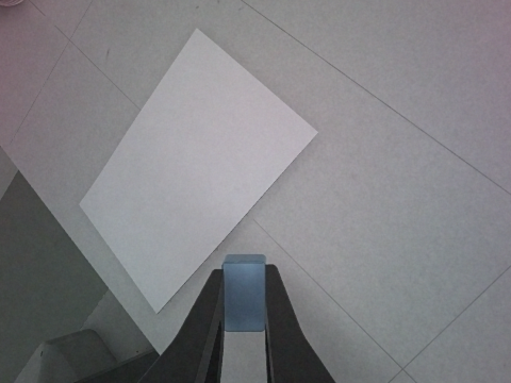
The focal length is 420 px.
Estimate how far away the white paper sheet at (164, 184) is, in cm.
27.0
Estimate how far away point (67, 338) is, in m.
0.85
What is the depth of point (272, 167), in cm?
22.6
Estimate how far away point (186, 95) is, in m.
0.25
